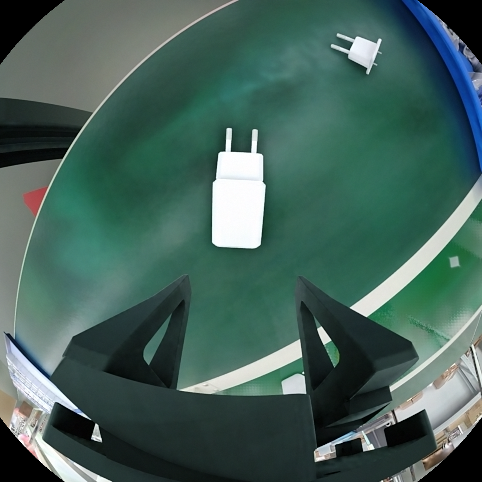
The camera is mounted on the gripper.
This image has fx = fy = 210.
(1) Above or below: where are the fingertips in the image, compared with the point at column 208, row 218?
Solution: below
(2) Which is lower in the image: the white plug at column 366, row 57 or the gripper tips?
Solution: the gripper tips
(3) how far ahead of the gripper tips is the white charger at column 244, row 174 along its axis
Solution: around 6.0 cm
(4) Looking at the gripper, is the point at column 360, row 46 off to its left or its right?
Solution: right
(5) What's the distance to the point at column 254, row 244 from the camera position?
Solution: around 15.3 cm
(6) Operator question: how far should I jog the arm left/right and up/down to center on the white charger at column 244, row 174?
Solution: right: 0.0 cm, then up: 5.0 cm
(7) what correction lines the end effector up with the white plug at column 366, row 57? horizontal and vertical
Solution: right: 10.7 cm, then up: 16.7 cm
